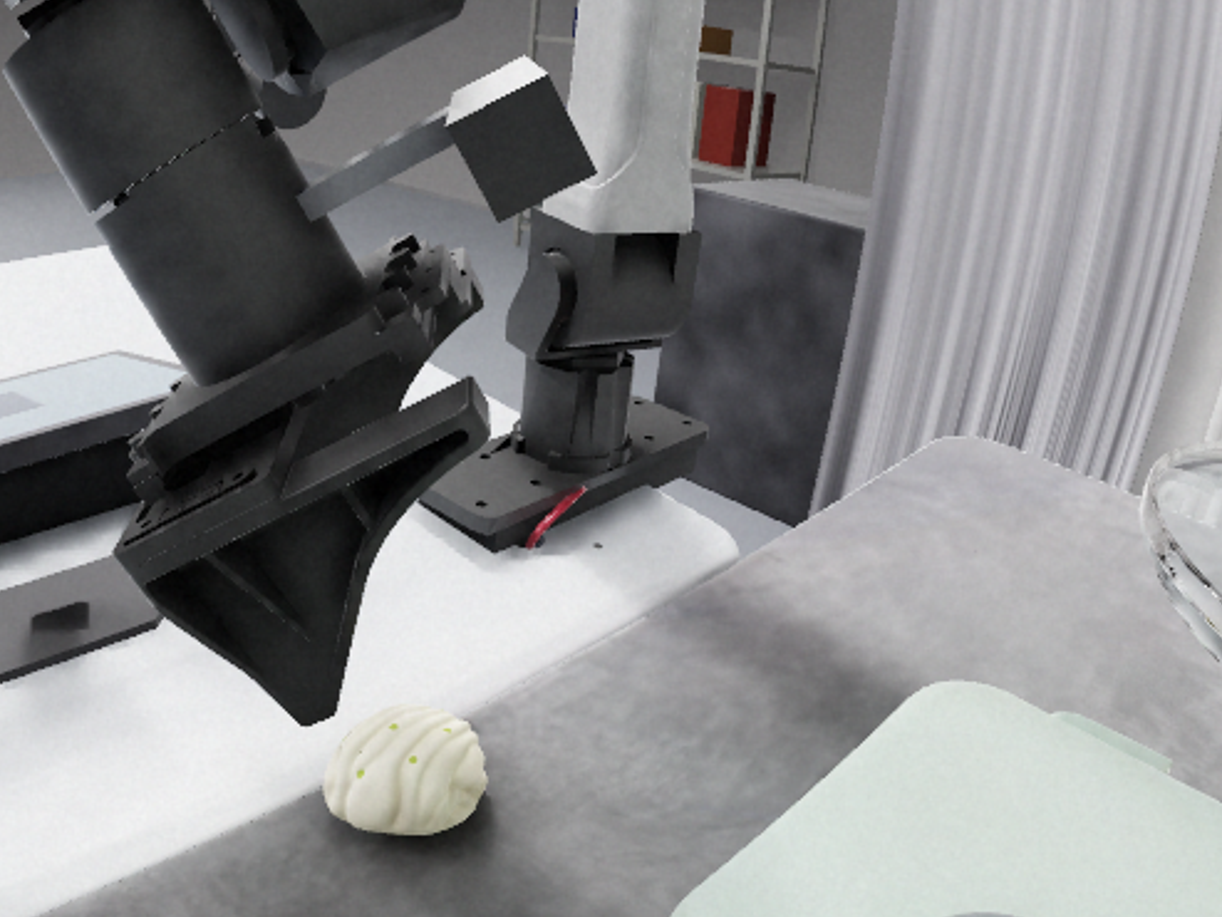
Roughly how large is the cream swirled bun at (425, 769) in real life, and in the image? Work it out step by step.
Real span ≈ 5.5 cm
Endpoints: (327, 769), (483, 769)
Apparent span = 483 - 327 = 156 px
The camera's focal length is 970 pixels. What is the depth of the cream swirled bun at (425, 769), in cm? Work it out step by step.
Distance = focal length · real span / apparent span = 970 · 5.5 / 156 = 34.2 cm
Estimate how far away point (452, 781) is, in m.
0.315
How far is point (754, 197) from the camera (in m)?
2.082
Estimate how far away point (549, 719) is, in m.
0.385
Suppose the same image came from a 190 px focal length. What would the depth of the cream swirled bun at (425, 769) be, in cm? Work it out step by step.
Distance = focal length · real span / apparent span = 190 · 5.5 / 156 = 6.7 cm
